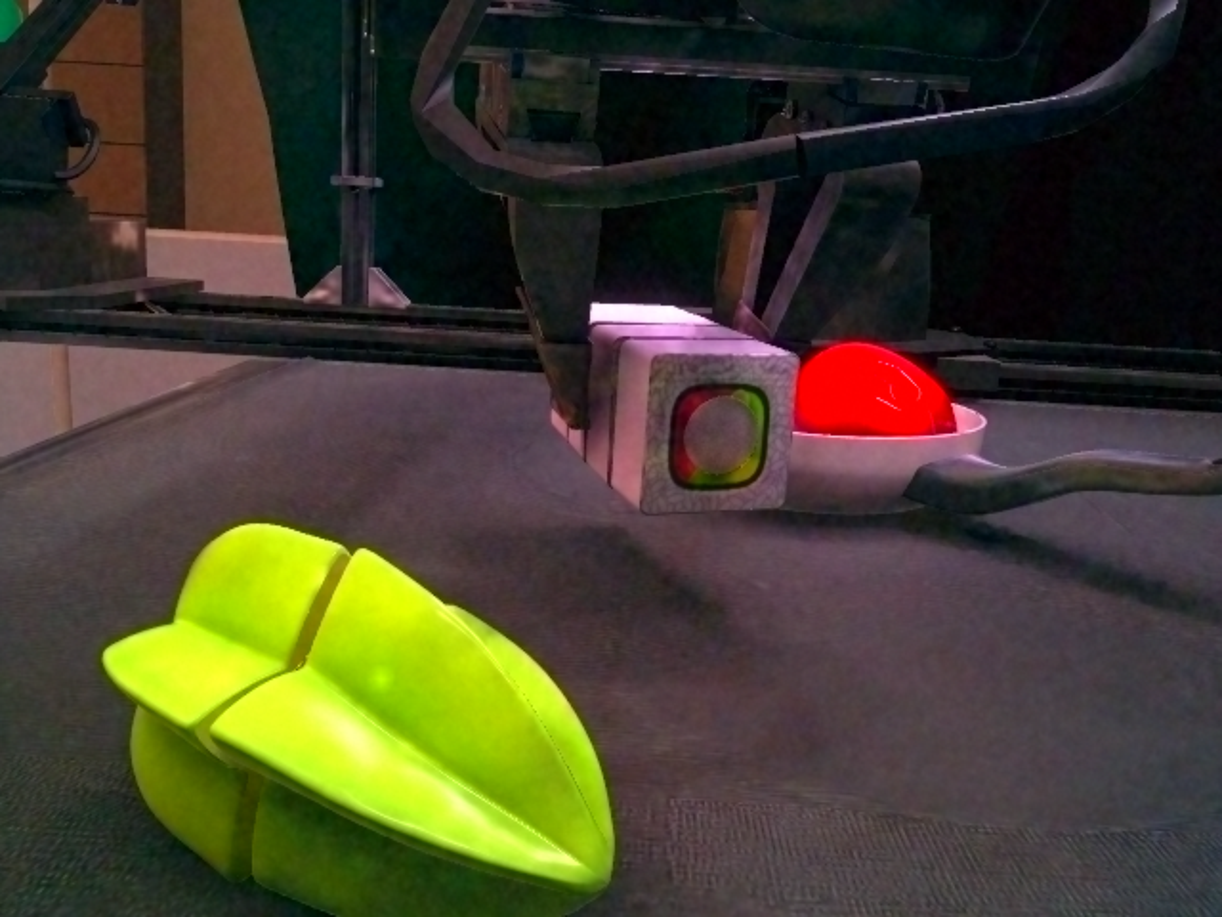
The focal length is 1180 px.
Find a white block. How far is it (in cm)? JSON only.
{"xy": [715, 436], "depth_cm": 26.8}
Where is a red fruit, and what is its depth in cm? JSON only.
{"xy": [927, 390], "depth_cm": 37.7}
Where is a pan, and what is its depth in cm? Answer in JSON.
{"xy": [839, 474], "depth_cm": 36.5}
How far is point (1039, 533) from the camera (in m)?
0.381
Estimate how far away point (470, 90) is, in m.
0.846
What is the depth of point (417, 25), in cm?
23.6
